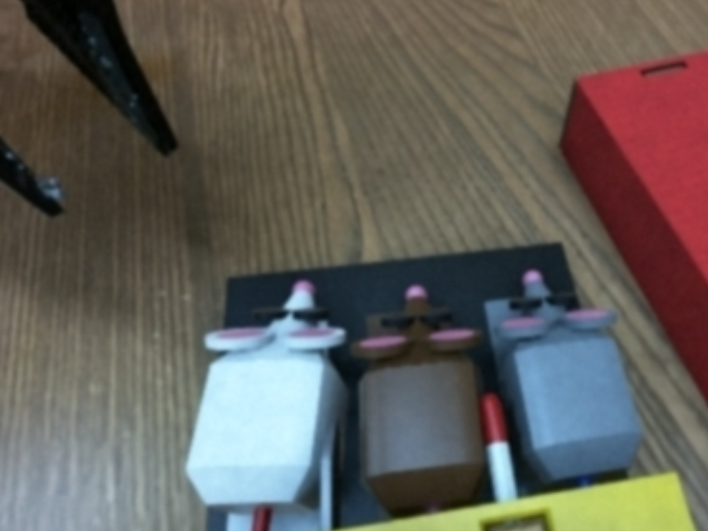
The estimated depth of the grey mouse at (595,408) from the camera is 137 millimeters.
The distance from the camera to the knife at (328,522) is 137 millimeters.
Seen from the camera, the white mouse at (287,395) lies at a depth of 161 millimeters.
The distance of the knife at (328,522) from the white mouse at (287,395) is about 40 millimeters.
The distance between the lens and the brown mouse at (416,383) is 154 millimeters.
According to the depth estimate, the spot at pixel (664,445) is 165 millimeters from the camera.
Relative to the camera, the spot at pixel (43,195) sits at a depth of 177 millimeters.
